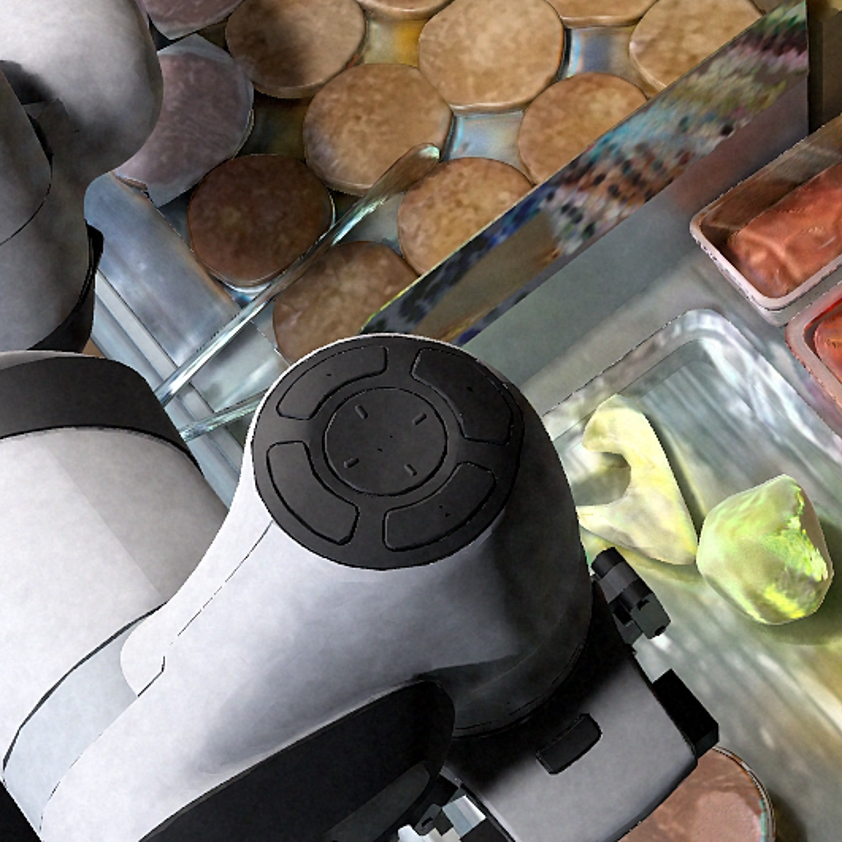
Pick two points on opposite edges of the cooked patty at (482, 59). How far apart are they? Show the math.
Physical span ≈ 10.1 cm
Edges: (439, 93), (552, 6)
Apparent span = √((552 − 439)² + (93 − 6)²) = 143 px
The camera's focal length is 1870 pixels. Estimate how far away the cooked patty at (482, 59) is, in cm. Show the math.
Distance from the camera = focal length × physical span / apparent span = 1870 × 10.1 / 143 = 132.1 cm
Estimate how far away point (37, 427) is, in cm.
52.2
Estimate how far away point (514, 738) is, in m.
0.589
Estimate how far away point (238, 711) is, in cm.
47.8
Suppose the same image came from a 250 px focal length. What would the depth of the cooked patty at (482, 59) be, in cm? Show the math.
Distance from the camera = focal length × physical span / apparent span = 250 × 10.1 / 143 = 17.7 cm
